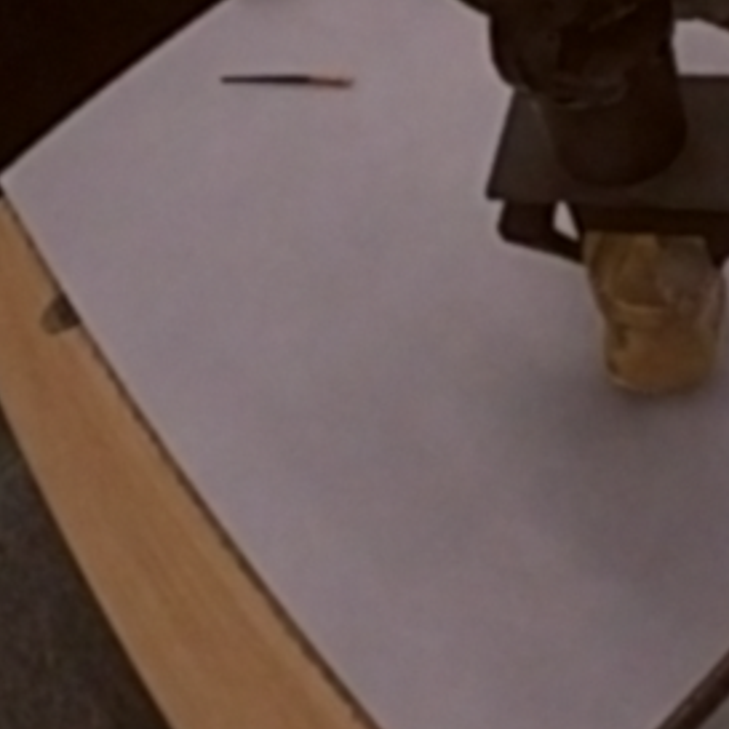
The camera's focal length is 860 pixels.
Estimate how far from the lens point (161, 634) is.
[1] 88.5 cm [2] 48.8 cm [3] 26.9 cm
2
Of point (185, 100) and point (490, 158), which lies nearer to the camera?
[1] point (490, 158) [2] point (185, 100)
1
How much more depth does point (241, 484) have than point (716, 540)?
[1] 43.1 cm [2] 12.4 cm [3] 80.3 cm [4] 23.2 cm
2
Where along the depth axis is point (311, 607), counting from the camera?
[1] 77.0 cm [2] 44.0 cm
2
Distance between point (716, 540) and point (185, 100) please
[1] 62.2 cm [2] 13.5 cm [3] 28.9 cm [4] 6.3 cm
1
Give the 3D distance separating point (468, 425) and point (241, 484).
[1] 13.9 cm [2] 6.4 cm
1
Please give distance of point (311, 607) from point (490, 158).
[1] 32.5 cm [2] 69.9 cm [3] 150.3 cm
1
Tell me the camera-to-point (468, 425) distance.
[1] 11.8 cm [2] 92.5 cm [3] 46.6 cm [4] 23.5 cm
3
